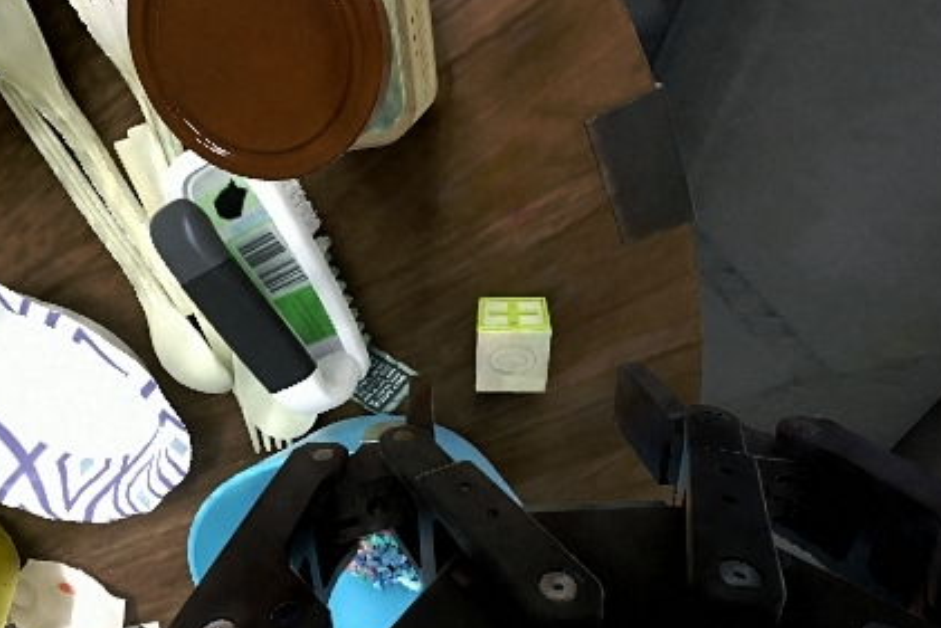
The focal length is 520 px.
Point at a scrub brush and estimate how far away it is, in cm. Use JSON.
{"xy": [278, 322], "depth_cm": 17.1}
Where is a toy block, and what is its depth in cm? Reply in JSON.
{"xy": [506, 338], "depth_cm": 20.3}
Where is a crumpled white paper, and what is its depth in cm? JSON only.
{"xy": [59, 595], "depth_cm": 37.6}
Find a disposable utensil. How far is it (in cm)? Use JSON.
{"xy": [5, 32], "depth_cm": 17.6}
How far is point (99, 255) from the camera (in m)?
0.233
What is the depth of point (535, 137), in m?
0.190
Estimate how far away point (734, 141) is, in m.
0.781
